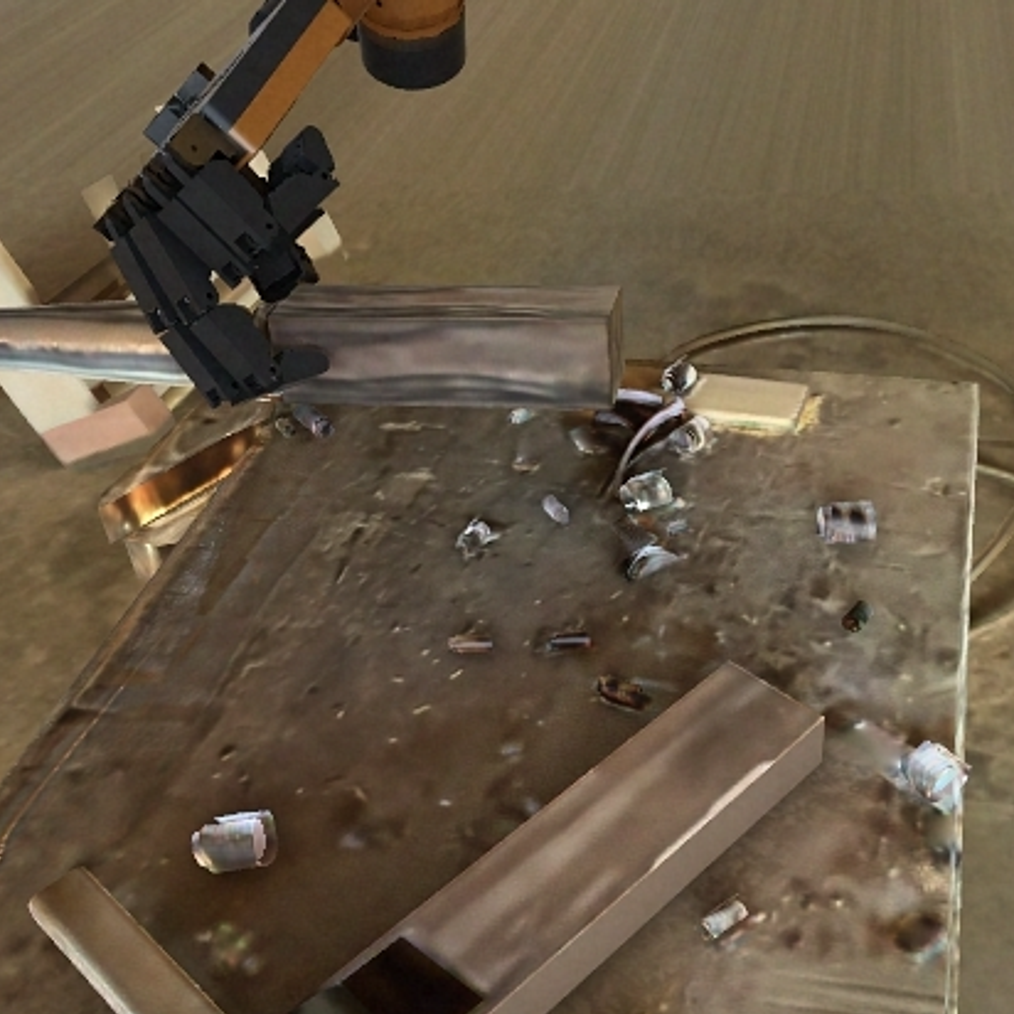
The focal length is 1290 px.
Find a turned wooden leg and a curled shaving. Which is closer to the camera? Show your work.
Turned wooden leg: at (422, 365), depth ≈ 76.7 cm
Curled shaving: at (217, 852), depth ≈ 59.4 cm
Comparison: 59.4 < 76.7
Closer: curled shaving
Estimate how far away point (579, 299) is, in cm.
76.3
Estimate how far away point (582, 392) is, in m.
0.760
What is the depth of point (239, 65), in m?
0.678
